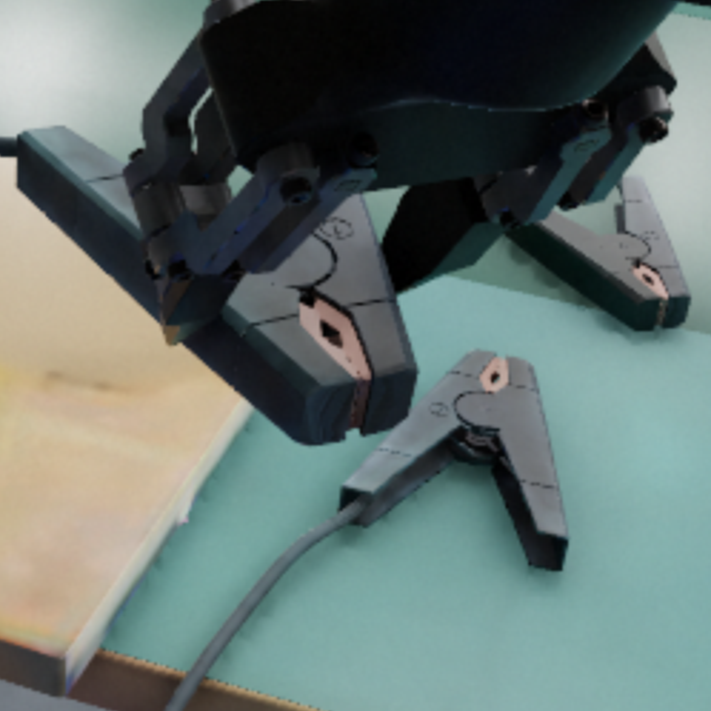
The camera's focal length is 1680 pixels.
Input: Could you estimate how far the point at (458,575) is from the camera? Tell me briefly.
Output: Depth: 0.636m.
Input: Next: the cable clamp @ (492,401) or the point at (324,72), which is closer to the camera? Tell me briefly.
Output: The closer one is the point at (324,72).
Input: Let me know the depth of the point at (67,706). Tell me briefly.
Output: That's 1.562m.
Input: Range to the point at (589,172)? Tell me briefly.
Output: Roughly 0.352m.
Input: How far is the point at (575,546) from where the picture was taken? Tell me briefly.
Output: About 0.657m from the camera.
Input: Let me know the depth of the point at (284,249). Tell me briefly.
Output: 0.324m or so.
